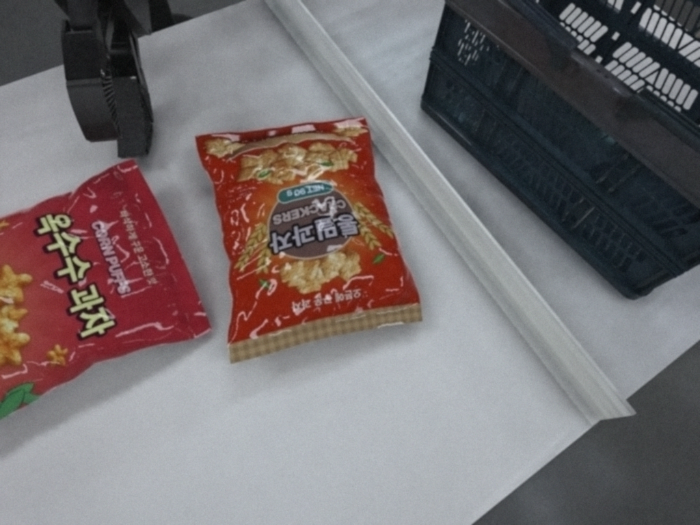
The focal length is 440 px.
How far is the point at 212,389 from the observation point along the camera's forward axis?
1.180ft

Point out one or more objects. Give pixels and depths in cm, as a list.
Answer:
- dark teal crate (558, 122): 36.5 cm
- red snack bag (124, 274): 35.2 cm
- white divider strip (510, 290): 38.8 cm
- red-orange snack bag (299, 271): 35.3 cm

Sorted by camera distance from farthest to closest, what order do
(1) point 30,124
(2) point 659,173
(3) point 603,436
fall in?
(3) point 603,436 → (1) point 30,124 → (2) point 659,173

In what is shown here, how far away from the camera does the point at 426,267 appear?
414 millimetres

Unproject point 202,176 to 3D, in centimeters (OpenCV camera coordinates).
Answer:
(-14.9, -8.7, 44.3)

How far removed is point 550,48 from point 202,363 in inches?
14.44

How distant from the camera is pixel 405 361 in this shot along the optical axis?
1.236ft

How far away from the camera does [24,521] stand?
1.036ft

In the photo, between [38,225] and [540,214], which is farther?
[540,214]

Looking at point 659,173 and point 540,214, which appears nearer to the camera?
point 659,173

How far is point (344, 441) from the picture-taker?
34.8 cm

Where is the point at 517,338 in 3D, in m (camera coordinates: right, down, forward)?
(0.149, 0.067, 0.390)

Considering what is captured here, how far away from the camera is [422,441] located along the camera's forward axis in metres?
0.351

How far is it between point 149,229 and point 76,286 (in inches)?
2.94

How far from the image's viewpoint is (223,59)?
1.674 ft

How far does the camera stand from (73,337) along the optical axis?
32.2 centimetres

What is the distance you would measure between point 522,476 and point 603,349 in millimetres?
136

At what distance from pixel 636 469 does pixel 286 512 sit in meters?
1.075
